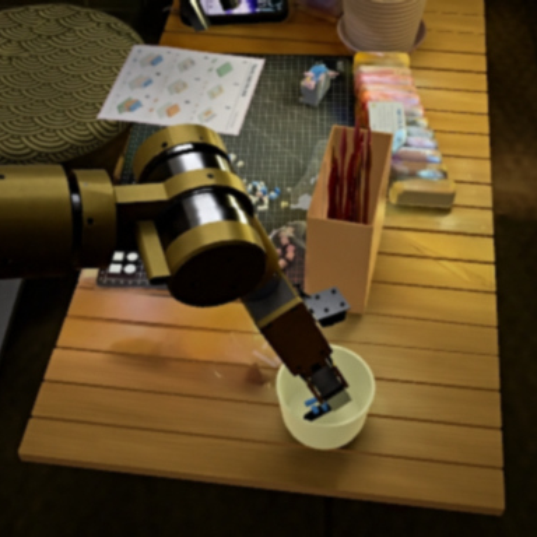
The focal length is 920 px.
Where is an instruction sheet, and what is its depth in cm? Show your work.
Location: (189, 97)
Edge pixels: (116, 80), (251, 97)
Apparent span = sqrt((251 - 116)**2 + (97 - 80)**2) = 136 px
True span ~ 19.8 cm
Depth = focal length * true span / apparent span = 920 * 19.8 / 136 = 133.9 cm
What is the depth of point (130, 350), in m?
1.00
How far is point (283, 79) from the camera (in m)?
1.30
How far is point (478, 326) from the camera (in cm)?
101.0
